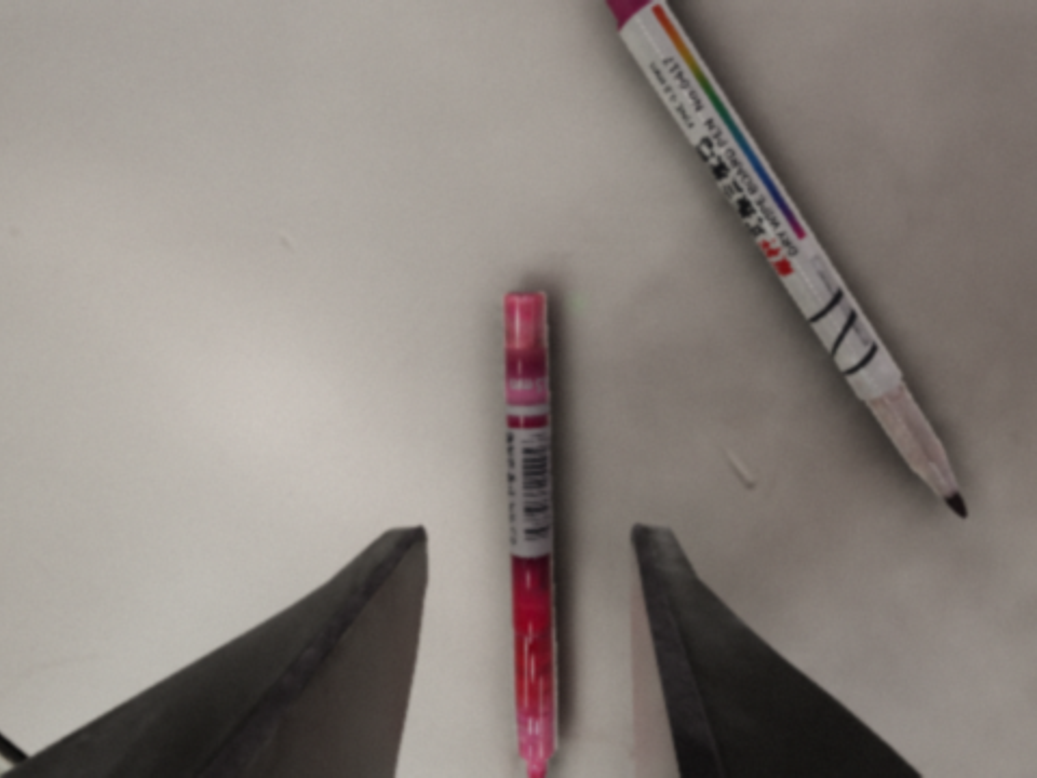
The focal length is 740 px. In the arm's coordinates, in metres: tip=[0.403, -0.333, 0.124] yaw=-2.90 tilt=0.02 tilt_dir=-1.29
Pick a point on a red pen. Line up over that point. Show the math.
Red pen: pixel (536, 692)
Going straight down, the gripper lands at: (545, 537)
Error right in the image ~ -0.003 m
Error up in the image ~ -0.036 m
Image right, in the arm's axes = (cos(yaw), sin(yaw)) = (cos(-2.90), sin(-2.90)) = (-0.971, -0.239)
Image up, in the arm's axes = (-sin(yaw), cos(yaw)) = (0.239, -0.971)
Move = error right * image right + error up * image up = -0.003 * (-0.971, -0.239) + (-0.036) * (0.239, -0.971) = (-0.006, 0.036) m
Target = tip + move = (0.403, -0.333) + (-0.006, 0.036) = (0.397, -0.297) m
Length of the move = sqrt((-0.006)**2 + 0.036**2) = 0.036 m
Already lined up (within 0.02 m)? 0.036 >= 0.02, so no
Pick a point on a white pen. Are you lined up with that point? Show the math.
White pen: pixel (679, 83)
Going straight down, the gripper lands at: (545, 537)
Error right in the image ~ 0.029 m
Error up in the image ~ 0.098 m
Image right, in the arm's axes = (cos(yaw), sin(yaw)) = (cos(-2.90), sin(-2.90)) = (-0.971, -0.239)
Image up, in the arm's axes = (-sin(yaw), cos(yaw)) = (0.239, -0.971)
Move = error right * image right + error up * image up = 0.029 * (-0.971, -0.239) + 0.098 * (0.239, -0.971) = (-0.005, -0.102) m
Target = tip + move = (0.403, -0.333) + (-0.005, -0.102) = (0.398, -0.435) m
Length of the move = sqrt((-0.005)**2 + (-0.102)**2) = 0.102 m
Lined up (within 0.02 m)? 0.102 >= 0.02, so no
